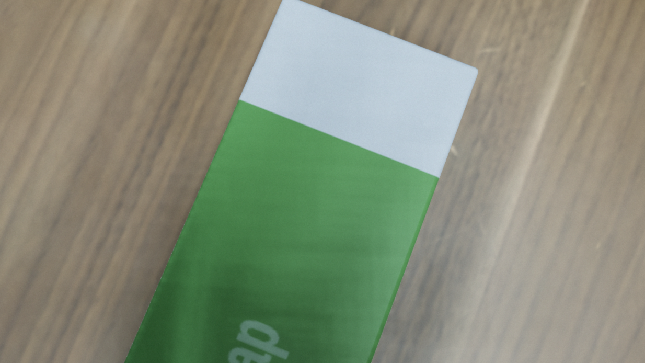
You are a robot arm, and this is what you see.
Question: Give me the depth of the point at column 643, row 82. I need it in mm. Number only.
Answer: 252

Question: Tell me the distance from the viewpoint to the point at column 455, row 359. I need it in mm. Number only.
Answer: 232

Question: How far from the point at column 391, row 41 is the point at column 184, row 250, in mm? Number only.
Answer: 80

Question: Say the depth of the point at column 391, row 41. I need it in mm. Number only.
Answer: 189

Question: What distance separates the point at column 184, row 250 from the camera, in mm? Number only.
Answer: 177

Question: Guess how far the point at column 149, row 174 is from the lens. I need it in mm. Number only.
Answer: 240

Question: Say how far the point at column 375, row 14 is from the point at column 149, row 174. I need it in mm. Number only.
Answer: 101

